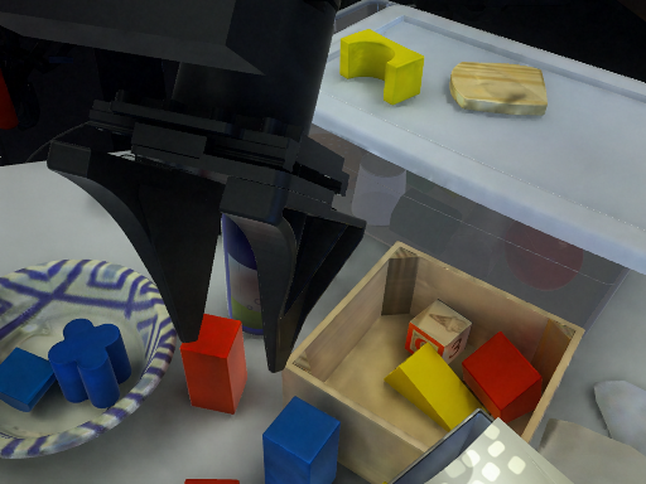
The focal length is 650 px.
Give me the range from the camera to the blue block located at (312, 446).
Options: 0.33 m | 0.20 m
0.33 m
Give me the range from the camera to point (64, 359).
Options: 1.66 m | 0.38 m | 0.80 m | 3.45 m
0.38 m
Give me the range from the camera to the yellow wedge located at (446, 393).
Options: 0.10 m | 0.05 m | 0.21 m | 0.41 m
0.41 m
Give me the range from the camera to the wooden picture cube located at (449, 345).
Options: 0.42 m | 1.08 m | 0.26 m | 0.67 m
0.42 m
